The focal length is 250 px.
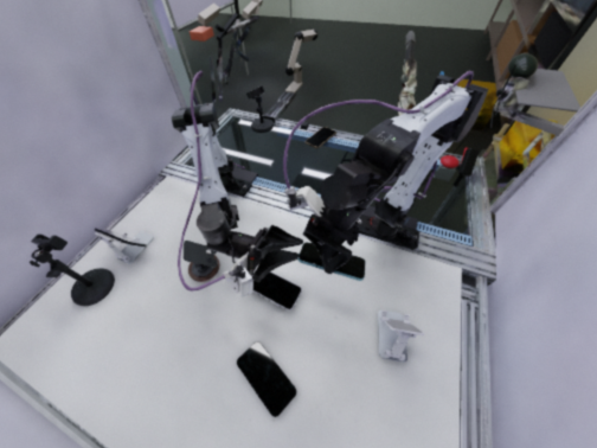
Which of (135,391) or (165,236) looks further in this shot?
(165,236)

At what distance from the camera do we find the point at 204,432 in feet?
1.74

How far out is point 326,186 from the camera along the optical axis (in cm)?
40.3

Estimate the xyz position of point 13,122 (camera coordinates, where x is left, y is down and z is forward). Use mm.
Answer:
(702, -250, 561)

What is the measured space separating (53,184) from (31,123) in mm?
167

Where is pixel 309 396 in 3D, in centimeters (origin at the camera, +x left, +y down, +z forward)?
(-2.0, 38.3, 57.0)

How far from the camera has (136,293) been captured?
2.320ft

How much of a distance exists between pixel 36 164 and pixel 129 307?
462 mm

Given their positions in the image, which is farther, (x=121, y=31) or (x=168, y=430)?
(x=121, y=31)

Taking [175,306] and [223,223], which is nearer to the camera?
[223,223]

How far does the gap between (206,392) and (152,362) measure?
0.16 meters

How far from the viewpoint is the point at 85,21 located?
24.97 inches

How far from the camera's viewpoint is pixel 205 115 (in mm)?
531

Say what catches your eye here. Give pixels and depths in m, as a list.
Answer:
- white phone stand [392,341]: 0.629 m
- black phone stand [95,290]: 0.690 m

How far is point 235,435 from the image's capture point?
1.733ft

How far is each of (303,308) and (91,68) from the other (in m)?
0.92

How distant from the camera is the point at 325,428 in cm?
53.8

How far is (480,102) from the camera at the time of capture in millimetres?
487
